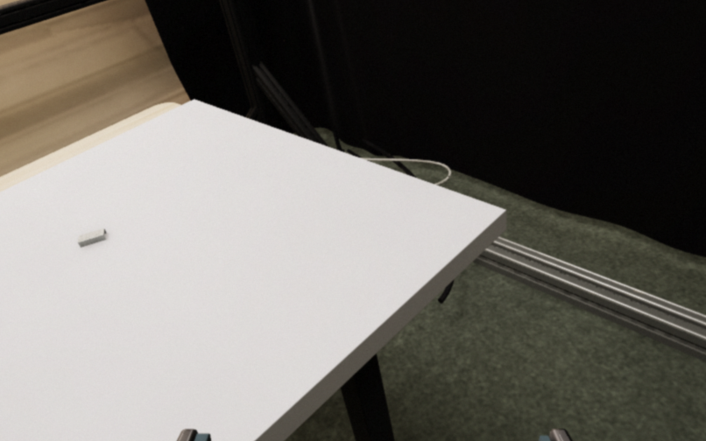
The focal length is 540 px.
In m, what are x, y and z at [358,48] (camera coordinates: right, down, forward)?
(0.017, -0.505, 1.576)

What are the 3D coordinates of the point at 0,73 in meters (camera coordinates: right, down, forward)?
(-1.001, -0.416, 1.532)

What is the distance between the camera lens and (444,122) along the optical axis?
61.37 inches

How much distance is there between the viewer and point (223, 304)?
0.41m

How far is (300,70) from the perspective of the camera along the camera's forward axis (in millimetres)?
1896

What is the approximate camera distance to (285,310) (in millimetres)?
393

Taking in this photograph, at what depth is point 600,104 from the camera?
1183mm

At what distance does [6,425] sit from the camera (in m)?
0.35

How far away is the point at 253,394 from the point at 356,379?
0.32m

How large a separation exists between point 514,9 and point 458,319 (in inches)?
28.10

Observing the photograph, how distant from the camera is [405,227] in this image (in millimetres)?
449

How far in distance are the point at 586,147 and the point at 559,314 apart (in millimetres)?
400

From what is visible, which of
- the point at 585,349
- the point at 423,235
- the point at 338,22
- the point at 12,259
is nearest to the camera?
the point at 423,235

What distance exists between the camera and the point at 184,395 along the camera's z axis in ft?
1.13

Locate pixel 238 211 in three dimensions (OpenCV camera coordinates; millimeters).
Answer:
(-108, -9, 510)

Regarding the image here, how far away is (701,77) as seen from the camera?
3.282 feet

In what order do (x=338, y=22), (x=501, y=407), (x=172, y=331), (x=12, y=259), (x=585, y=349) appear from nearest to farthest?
(x=172, y=331) → (x=12, y=259) → (x=501, y=407) → (x=585, y=349) → (x=338, y=22)

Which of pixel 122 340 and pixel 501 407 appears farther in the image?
pixel 501 407

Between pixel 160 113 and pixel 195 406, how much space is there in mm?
572

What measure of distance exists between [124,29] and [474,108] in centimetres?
114.6

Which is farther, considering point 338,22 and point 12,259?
point 338,22

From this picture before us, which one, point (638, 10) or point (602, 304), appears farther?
point (602, 304)

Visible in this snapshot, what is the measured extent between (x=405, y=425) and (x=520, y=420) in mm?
214
